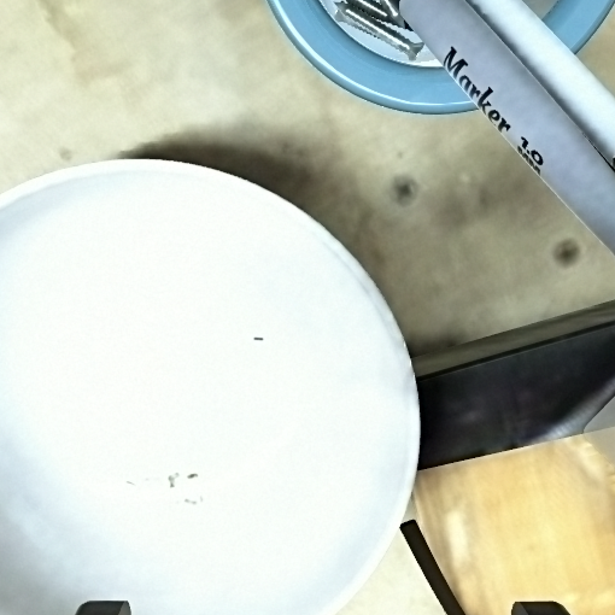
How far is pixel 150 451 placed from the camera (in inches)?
9.21

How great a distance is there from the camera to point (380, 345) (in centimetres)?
19.3

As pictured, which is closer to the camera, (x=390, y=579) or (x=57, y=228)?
(x=57, y=228)

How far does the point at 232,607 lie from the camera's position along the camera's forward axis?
21.6 cm

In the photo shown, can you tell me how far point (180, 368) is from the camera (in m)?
0.229

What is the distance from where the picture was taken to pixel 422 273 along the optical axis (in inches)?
9.15

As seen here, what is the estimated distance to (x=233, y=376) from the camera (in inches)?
9.06

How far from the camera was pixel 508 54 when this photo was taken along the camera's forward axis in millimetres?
149

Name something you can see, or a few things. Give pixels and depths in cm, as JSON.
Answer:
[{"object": "grey felt marker", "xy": [498, 92], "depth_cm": 14.5}, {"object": "white bowl", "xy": [68, 341], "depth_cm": 22.4}]

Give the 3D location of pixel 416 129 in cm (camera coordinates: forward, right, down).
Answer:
(22.3, 3.3, -5.4)

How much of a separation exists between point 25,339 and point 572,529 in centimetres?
18.0

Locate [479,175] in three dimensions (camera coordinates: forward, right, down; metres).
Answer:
(0.227, 0.053, -0.041)

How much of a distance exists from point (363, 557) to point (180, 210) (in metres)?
0.108

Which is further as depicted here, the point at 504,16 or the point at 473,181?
the point at 473,181

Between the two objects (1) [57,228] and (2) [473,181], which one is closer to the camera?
(1) [57,228]

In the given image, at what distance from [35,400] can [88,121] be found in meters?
0.088

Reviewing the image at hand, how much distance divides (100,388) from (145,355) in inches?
0.72

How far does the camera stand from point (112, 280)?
0.220 meters
